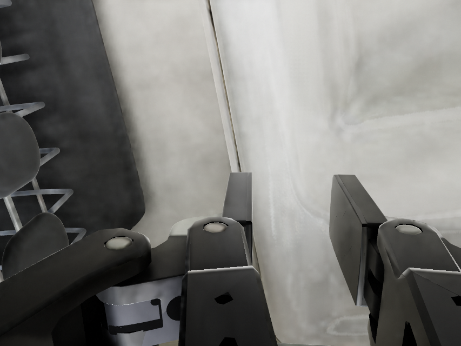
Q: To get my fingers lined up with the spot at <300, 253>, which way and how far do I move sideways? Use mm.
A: Something like 25 millimetres right.
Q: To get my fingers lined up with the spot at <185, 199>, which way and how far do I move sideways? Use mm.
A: Something like 67 millimetres left.
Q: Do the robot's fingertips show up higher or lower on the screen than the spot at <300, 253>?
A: The robot's fingertips are higher in the shot.
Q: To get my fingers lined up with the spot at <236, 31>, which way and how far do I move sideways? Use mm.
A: Something like 22 millimetres left.
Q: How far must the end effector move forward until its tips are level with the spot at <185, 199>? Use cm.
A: About 19.3 centimetres along the axis.
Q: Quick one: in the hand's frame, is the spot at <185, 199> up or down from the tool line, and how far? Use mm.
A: Shift 77 millimetres down.
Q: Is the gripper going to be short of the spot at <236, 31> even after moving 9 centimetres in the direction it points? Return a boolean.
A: True
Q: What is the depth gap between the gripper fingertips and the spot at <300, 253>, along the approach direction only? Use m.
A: Estimated 0.165 metres.
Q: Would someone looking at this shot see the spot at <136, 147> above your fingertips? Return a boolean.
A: True.
